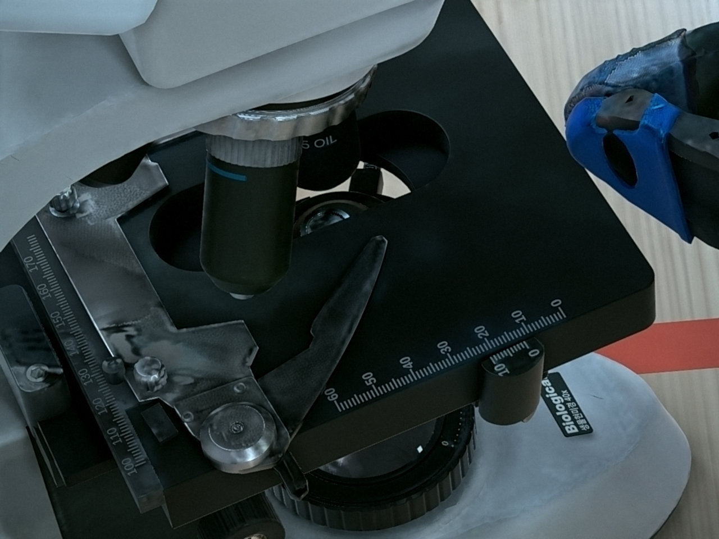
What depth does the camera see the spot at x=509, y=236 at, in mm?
704 mm
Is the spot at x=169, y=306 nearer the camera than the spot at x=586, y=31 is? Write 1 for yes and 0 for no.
1
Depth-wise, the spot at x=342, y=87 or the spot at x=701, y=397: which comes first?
the spot at x=342, y=87
